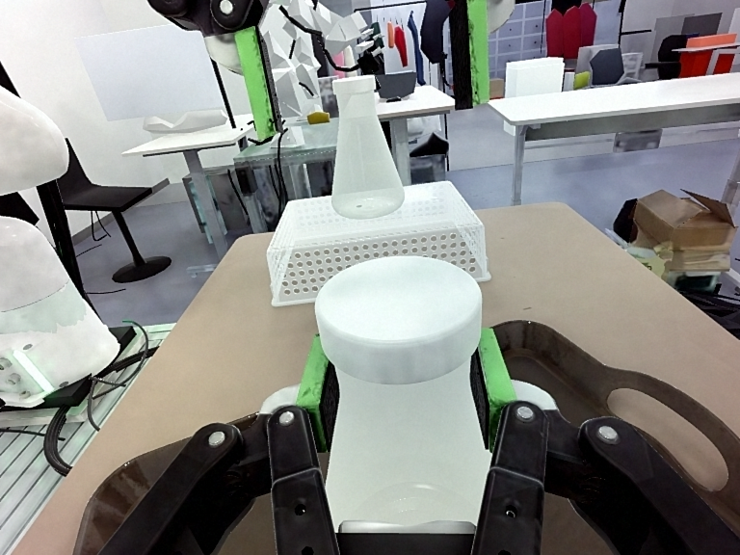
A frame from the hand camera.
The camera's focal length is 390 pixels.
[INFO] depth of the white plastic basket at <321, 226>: 0.531 m
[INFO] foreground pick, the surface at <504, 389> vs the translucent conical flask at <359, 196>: the surface at <504, 389>
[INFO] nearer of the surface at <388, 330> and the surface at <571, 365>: the surface at <388, 330>
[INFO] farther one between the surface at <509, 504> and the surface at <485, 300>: the surface at <485, 300>
